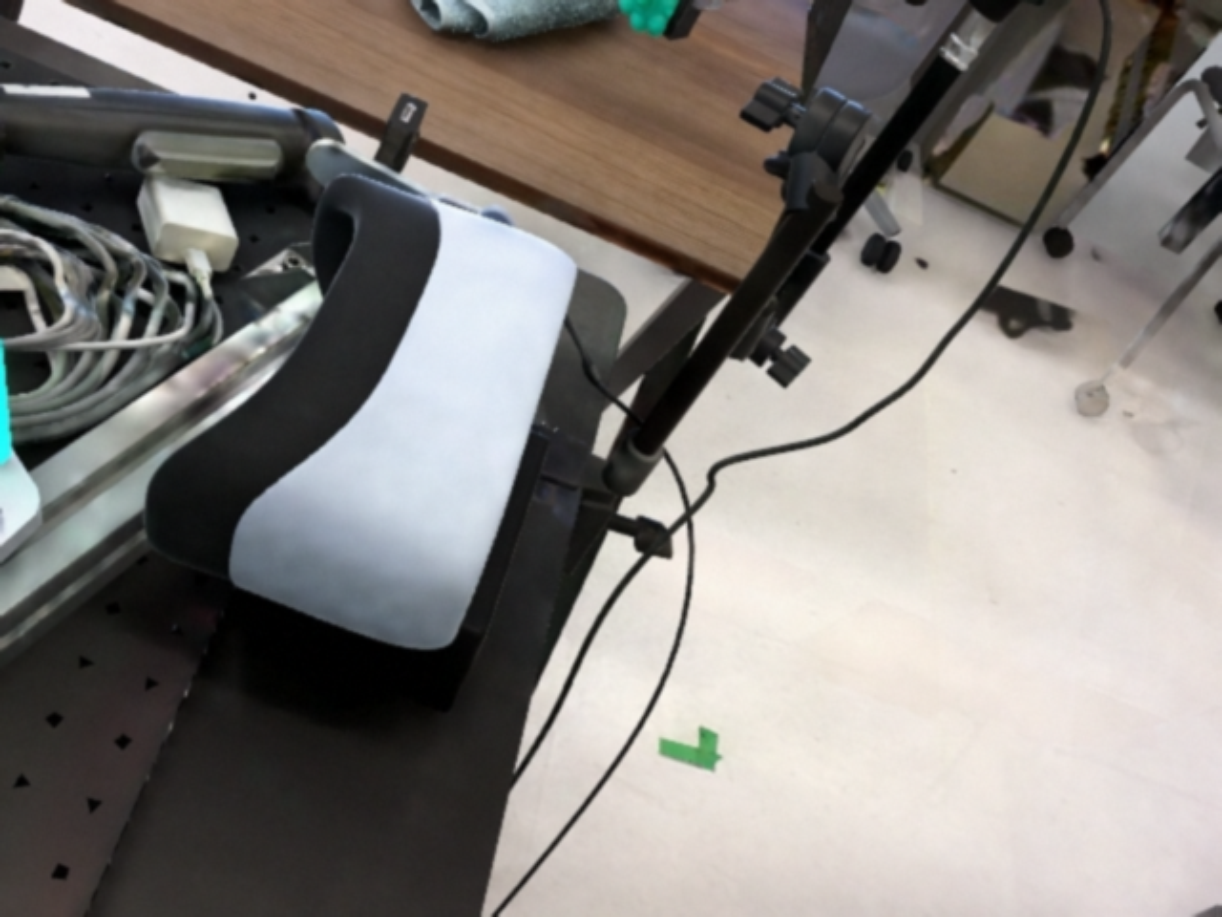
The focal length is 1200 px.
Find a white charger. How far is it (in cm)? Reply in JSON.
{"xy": [165, 205], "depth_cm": 56.4}
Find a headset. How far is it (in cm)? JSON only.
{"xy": [386, 535], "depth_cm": 39.0}
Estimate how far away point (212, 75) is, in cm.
181.0
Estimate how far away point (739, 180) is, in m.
0.86
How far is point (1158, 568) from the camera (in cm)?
197.6
